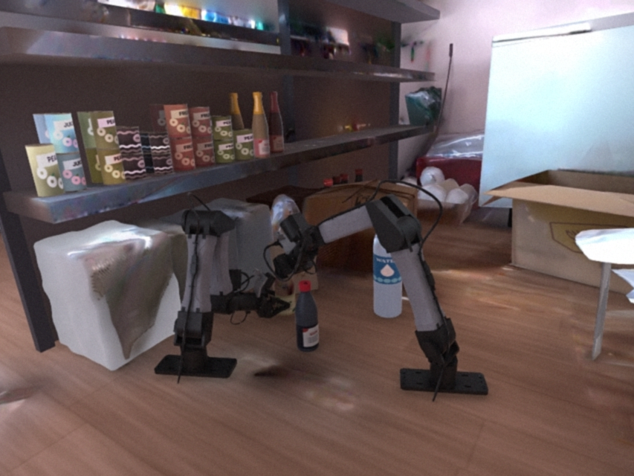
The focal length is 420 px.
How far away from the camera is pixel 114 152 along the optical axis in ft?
3.61

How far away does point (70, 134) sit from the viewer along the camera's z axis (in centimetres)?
101.8

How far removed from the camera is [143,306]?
3.779ft

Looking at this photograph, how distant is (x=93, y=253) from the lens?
1048 millimetres

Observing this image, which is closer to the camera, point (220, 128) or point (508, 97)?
point (220, 128)

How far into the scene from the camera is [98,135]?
3.529ft

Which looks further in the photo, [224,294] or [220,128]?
[220,128]

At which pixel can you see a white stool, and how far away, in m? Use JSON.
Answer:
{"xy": [628, 245], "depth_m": 0.947}

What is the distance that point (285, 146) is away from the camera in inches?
73.43

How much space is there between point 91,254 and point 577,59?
191.8cm

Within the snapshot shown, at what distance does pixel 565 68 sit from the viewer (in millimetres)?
1712

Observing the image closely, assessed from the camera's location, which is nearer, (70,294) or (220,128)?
(70,294)

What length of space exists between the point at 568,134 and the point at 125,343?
1.89 m

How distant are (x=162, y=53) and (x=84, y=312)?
702 mm

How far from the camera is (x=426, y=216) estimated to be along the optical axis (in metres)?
2.24

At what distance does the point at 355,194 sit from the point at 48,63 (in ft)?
3.28

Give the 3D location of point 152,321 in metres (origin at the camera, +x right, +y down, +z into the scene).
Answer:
(-0.459, 0.235, 1.183)

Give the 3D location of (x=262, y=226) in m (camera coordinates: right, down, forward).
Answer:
(-0.198, -0.042, 1.539)

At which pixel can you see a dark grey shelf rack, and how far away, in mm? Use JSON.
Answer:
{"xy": [126, 53], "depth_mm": 1029}
